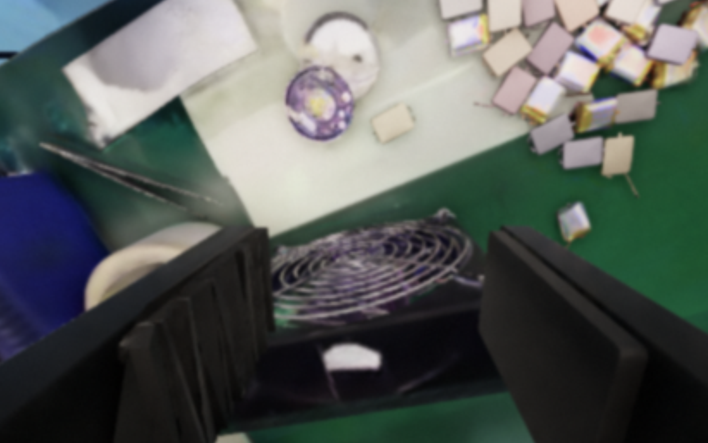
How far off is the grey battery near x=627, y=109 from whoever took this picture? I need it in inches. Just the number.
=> 8.1
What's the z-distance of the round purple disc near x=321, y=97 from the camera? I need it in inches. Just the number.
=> 8.4
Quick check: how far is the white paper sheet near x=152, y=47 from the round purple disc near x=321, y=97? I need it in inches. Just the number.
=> 4.2
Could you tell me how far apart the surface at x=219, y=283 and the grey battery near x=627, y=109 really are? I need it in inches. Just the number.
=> 10.0
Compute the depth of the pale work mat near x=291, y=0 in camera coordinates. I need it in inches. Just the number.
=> 8.3
